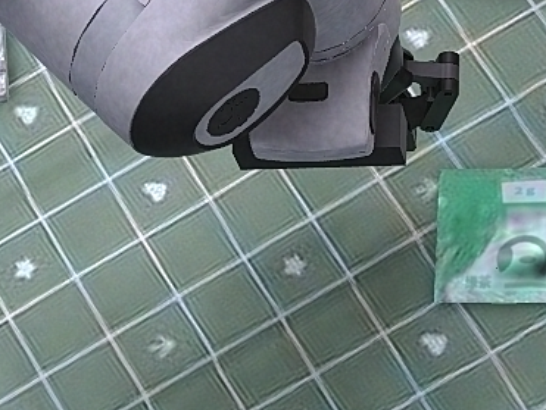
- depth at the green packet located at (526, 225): 1.59 metres
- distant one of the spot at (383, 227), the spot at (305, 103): the spot at (383, 227)
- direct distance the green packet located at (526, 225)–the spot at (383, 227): 0.09 metres
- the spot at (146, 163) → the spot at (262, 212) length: 0.09 metres
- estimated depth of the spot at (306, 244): 1.61 metres
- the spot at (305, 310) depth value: 1.60 metres
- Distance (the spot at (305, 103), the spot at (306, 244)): 0.29 metres
